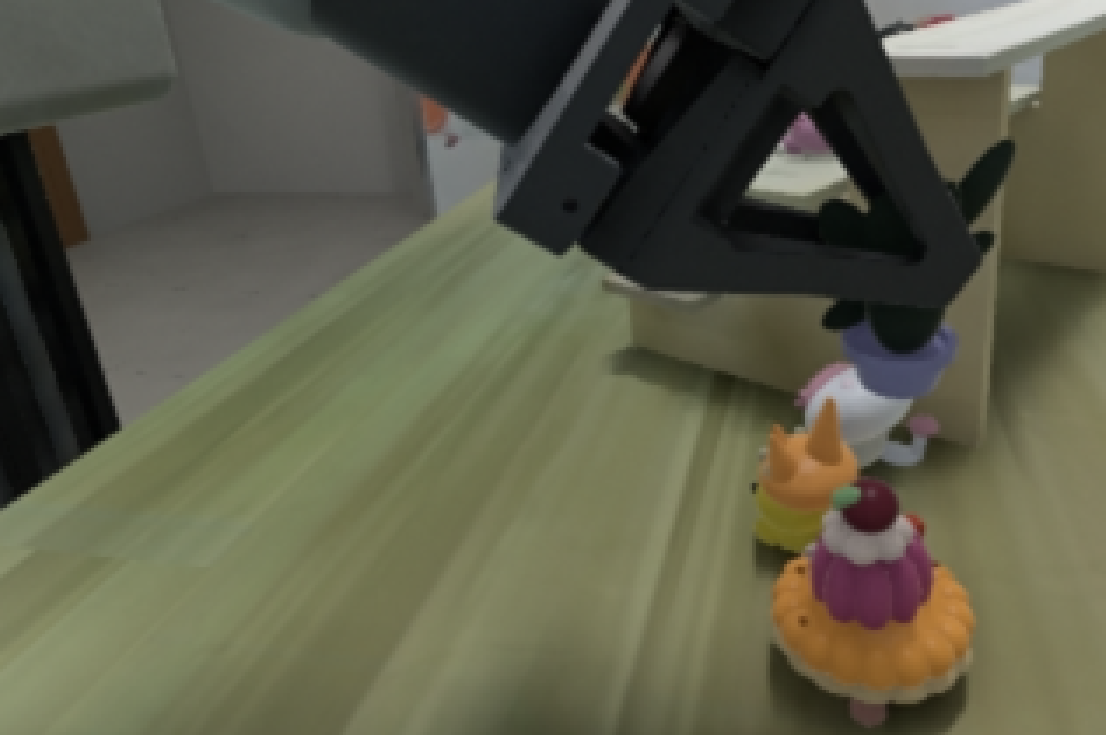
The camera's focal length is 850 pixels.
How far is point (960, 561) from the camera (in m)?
0.29
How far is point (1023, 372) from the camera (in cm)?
41.8
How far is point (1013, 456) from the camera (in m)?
0.35
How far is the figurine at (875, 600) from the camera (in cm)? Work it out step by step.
Actual size: about 4.9 cm
Edge pixels: (791, 661), (932, 560)
Size in the image = sqrt((932 - 791)^2 + (661 - 560)^2) = 173 px
Depth = focal length * actual size / size in the image = 850 * 4.9 / 173 = 24.1 cm
